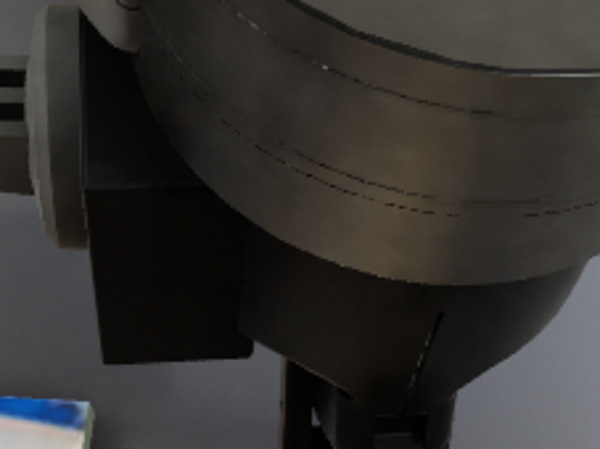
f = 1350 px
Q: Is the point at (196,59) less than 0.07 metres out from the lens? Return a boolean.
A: False
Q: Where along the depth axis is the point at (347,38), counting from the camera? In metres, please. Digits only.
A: 0.139
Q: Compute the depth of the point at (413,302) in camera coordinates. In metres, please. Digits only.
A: 0.199
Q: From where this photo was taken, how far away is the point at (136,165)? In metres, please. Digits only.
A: 0.191
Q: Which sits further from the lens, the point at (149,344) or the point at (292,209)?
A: point at (149,344)
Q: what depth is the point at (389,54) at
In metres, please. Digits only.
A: 0.139
